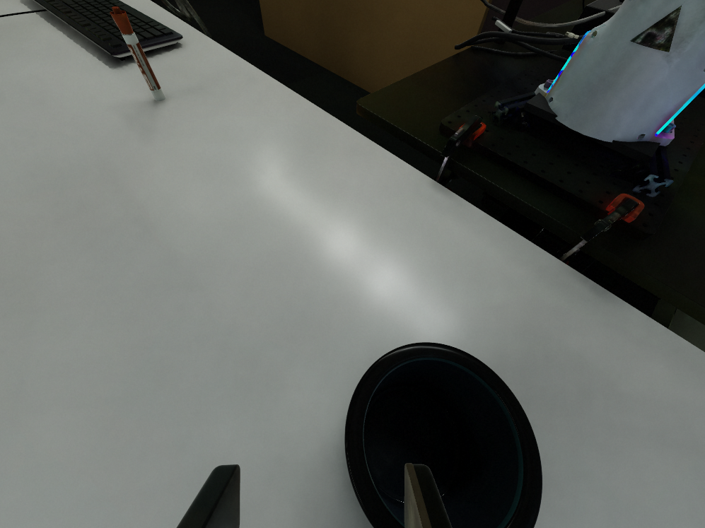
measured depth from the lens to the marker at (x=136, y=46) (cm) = 40.8
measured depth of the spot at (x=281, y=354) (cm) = 25.7
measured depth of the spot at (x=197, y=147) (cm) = 41.0
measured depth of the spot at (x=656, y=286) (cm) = 31.1
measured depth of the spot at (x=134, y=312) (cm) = 26.9
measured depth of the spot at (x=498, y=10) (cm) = 69.7
